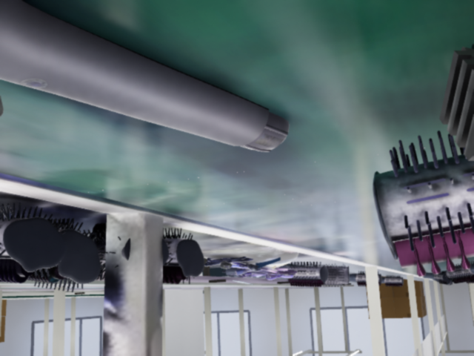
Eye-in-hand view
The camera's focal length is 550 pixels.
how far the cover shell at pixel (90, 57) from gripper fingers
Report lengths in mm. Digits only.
162
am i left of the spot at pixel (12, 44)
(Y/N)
N
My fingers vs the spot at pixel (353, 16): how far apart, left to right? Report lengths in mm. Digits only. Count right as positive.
+51
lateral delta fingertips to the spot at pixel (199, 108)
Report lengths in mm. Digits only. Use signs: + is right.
-18
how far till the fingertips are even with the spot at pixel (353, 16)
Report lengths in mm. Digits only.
147
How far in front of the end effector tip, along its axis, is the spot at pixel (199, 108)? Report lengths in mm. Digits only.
185
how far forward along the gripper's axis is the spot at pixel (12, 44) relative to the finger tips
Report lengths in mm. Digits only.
120
